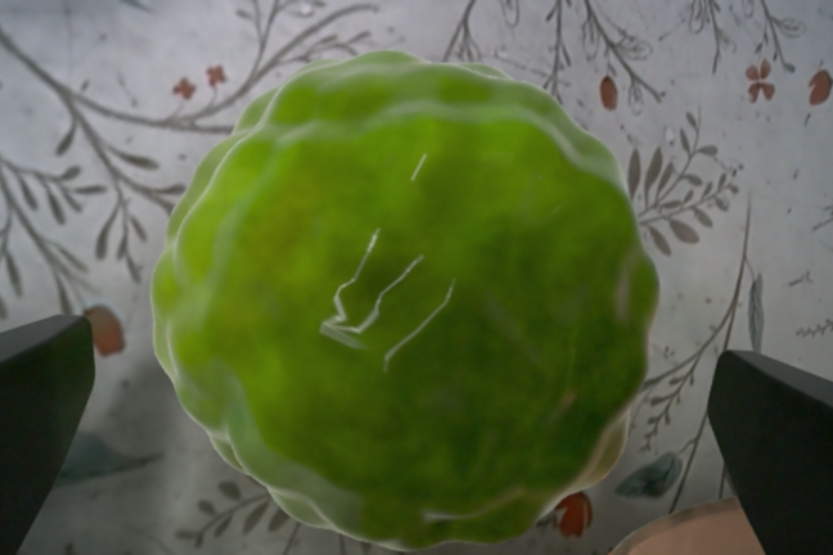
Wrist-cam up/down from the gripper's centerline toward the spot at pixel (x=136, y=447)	Down
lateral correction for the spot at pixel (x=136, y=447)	Left
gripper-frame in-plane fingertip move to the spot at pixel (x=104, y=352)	53 millimeters to the left, 12 millimeters down
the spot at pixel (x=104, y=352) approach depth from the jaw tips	30 millimeters
